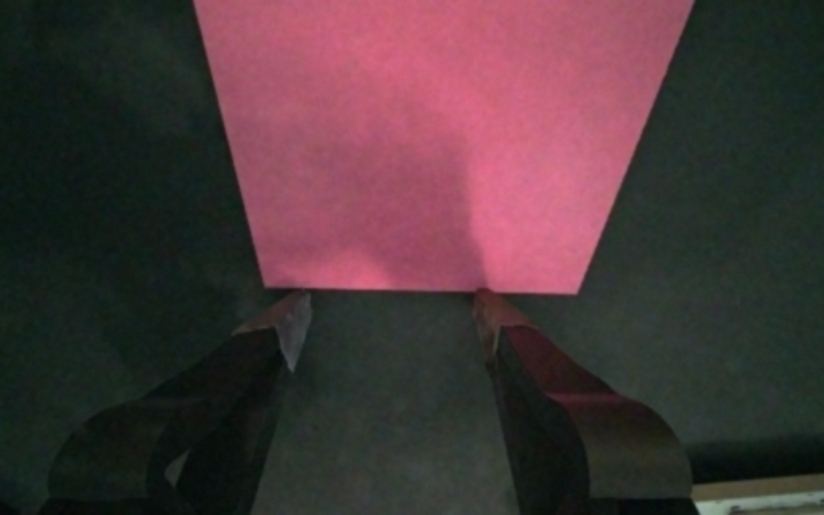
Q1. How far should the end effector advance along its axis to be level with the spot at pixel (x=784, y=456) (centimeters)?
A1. 0.6 centimeters

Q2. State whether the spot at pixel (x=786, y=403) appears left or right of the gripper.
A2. right

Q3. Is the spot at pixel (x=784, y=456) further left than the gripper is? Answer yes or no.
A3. no

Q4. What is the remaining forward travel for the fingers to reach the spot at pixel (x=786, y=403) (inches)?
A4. 0.2 inches

